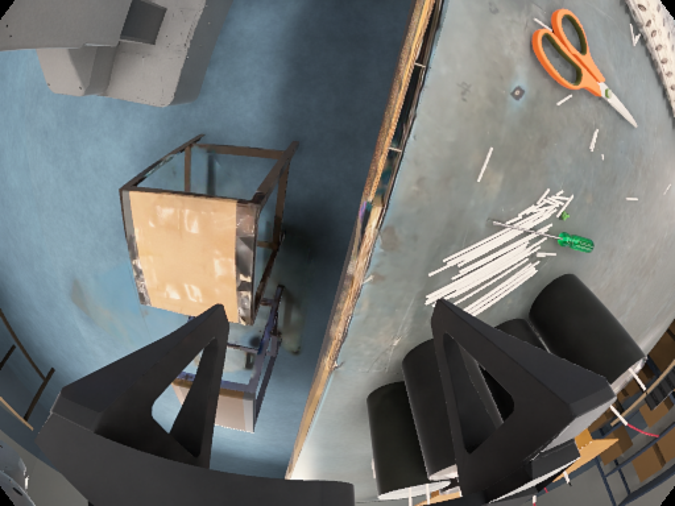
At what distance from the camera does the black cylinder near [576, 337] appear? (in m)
Roughly 0.227 metres.

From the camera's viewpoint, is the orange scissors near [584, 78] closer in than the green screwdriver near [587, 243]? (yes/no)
Yes.

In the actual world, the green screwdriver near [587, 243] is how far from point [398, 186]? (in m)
Roughly 0.254 metres.

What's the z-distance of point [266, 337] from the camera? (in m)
Roughly 1.036 metres.

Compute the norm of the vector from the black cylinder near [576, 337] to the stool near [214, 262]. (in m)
Roughly 0.627 metres.

